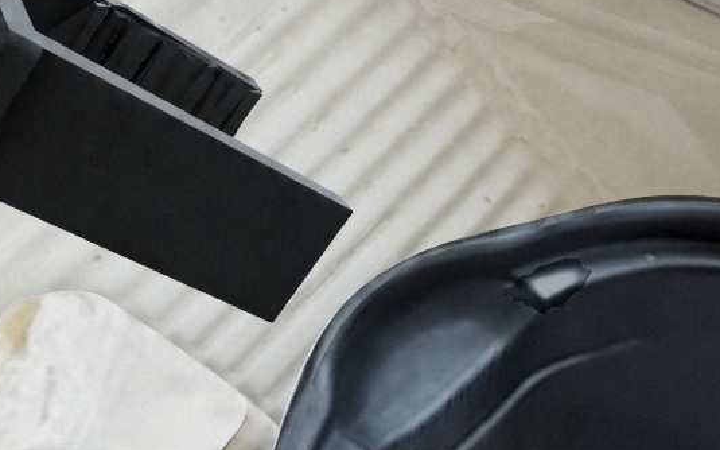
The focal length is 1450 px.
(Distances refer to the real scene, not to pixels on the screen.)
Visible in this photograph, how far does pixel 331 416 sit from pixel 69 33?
210 mm

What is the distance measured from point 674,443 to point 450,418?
0.108 meters

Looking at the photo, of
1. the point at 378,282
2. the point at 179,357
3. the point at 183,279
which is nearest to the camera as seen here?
the point at 183,279

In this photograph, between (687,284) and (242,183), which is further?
(687,284)

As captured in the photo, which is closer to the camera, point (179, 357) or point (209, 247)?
point (209, 247)

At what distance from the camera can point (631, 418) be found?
1.879ft

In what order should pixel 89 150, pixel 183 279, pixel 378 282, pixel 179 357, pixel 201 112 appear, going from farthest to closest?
pixel 179 357 > pixel 378 282 > pixel 201 112 > pixel 183 279 > pixel 89 150

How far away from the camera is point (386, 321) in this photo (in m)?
0.508

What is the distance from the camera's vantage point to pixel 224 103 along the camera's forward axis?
330 millimetres

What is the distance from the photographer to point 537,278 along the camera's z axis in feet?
1.728

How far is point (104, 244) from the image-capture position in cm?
26.9

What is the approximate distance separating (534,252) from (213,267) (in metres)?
0.257

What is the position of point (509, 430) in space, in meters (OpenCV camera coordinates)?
(0.057, 0.078, 0.556)

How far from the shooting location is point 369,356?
50.3 cm

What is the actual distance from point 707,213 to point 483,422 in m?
0.113

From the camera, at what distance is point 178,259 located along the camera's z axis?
0.910ft

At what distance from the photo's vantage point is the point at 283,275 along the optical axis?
28.8 cm

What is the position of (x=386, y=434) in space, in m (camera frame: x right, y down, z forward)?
(0.009, 0.072, 0.501)

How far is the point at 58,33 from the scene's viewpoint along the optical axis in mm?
311

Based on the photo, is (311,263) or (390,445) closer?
(311,263)

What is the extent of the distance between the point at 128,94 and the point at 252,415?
321 mm

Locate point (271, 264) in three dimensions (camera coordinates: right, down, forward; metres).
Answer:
(-0.018, 0.008, 0.286)

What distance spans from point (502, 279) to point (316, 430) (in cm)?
9.3
